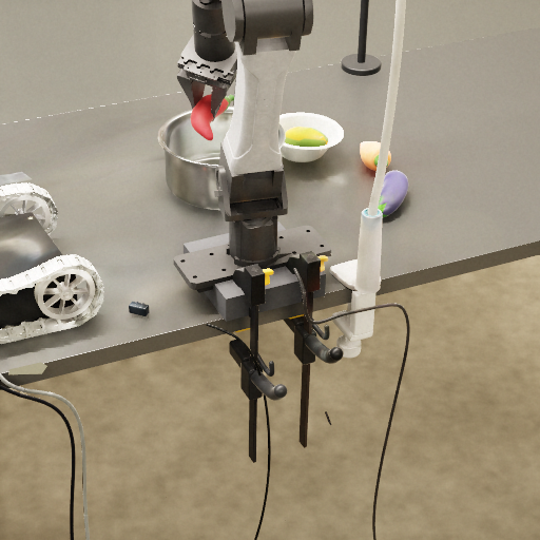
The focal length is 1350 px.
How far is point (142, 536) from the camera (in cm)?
241.2
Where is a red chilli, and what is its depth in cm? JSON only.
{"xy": [203, 114], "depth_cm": 188.8}
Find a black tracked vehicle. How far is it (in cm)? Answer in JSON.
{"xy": [22, 254], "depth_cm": 169.6}
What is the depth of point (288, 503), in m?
2.488
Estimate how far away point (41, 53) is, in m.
2.350
